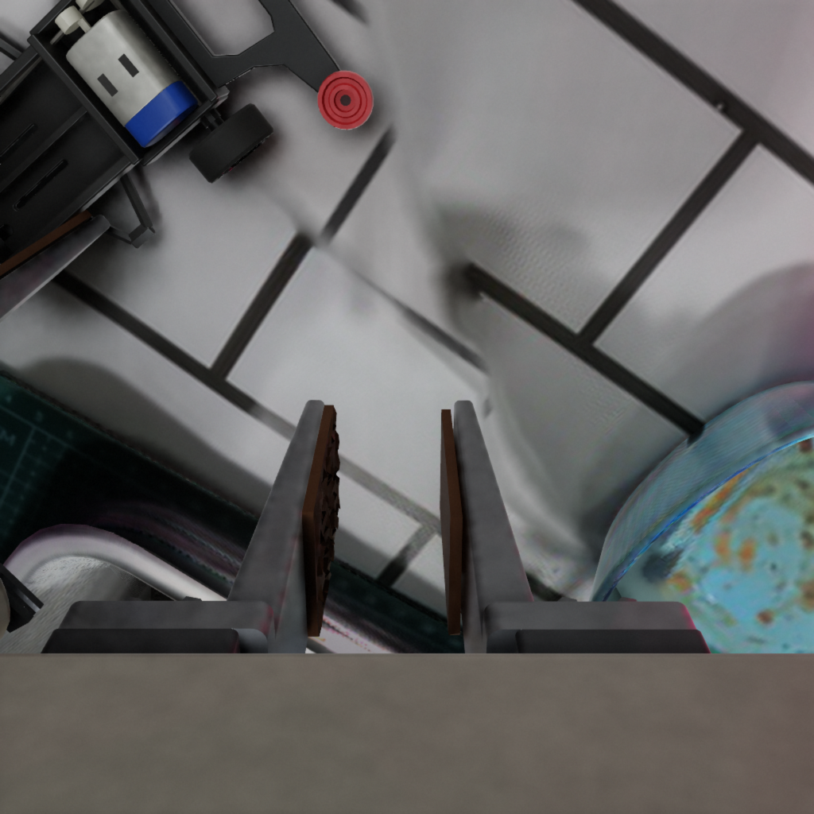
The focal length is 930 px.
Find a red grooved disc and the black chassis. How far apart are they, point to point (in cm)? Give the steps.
Red grooved disc: pixel (346, 90), depth ≈ 21.8 cm
Black chassis: pixel (101, 66), depth ≈ 21.4 cm
Difference in the image plane ≈ 5.7 cm
Depth difference = 21.8 − 21.4 = 0.4 cm
Total distance = √(difference in the image plane² + depth difference²) = √(5.7² + 0.4²) = 5.7 cm
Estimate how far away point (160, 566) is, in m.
0.255
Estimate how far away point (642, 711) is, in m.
0.097
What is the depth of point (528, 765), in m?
0.090
